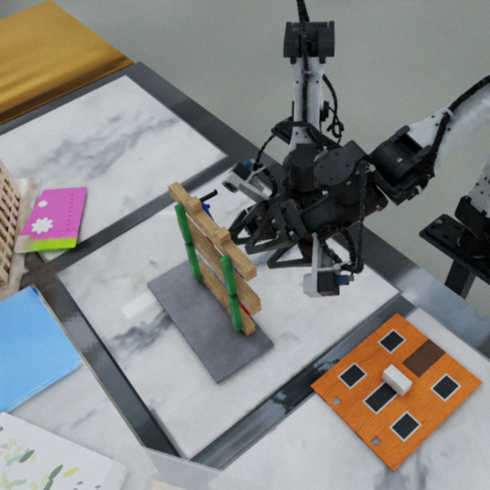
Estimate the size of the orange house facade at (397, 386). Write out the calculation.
Physical span: about 18.8 cm
Edge pixels: (357, 346), (437, 426)
Span in the image = sqrt((437 - 357)^2 + (426 - 346)^2) = 113 px
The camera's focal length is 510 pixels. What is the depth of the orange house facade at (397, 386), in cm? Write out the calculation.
Depth = focal length * physical span / span in the image = 510 * 18.8 / 113 = 84.8 cm
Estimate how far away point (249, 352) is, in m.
0.955
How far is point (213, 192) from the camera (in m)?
0.883
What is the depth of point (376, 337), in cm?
96.0
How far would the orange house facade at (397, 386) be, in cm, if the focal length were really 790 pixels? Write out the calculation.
Depth = focal length * physical span / span in the image = 790 * 18.8 / 113 = 131.4 cm
